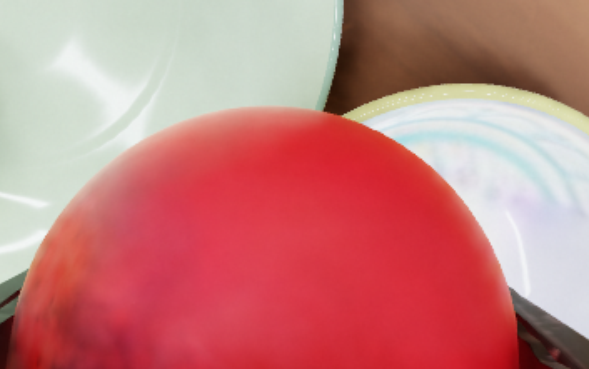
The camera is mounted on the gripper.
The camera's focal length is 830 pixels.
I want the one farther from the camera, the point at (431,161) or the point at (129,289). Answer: the point at (431,161)
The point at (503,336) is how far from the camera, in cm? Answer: 10.9 centimeters
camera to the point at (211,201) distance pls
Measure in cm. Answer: 10.1 centimeters
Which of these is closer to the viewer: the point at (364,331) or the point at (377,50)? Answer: the point at (364,331)
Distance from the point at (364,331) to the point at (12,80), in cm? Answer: 16.6 centimeters
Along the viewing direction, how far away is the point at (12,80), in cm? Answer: 22.8 centimeters
